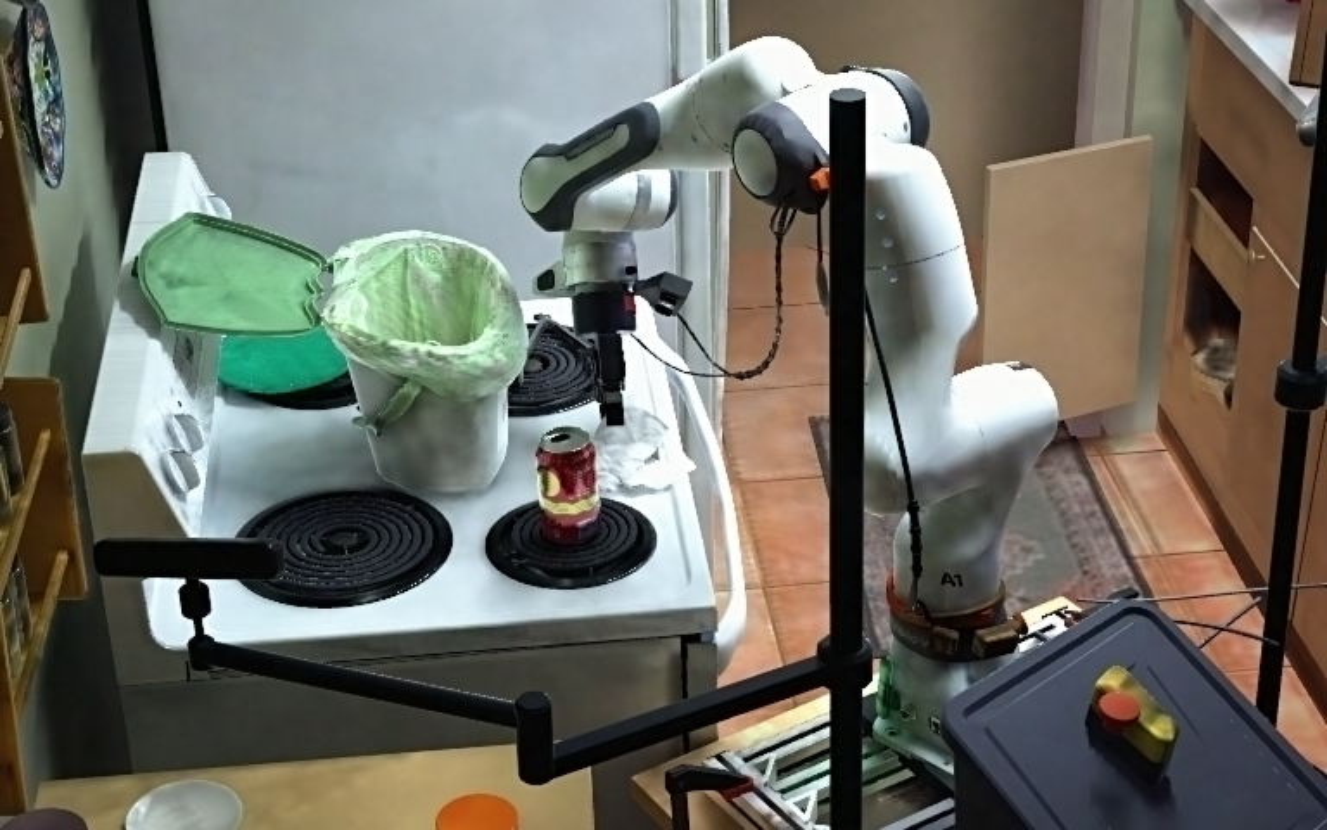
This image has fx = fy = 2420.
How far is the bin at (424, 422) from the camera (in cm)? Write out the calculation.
Actual size: about 41.5 cm
Edges: (229, 219), (507, 415)
Size in the image = sqrt((507 - 229)^2 + (415 - 219)^2) = 340 px
Depth = focal length * actual size / size in the image = 2420 * 41.5 / 340 = 295.4 cm
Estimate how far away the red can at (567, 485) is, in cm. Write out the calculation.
Actual size: about 12.9 cm
Edges: (563, 427), (573, 544)
Size in the image = sqrt((573 - 563)^2 + (544 - 427)^2) = 117 px
Depth = focal length * actual size / size in the image = 2420 * 12.9 / 117 = 266.8 cm
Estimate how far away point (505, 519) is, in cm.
274.4
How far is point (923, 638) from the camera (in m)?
2.512
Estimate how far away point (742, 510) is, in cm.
448.1
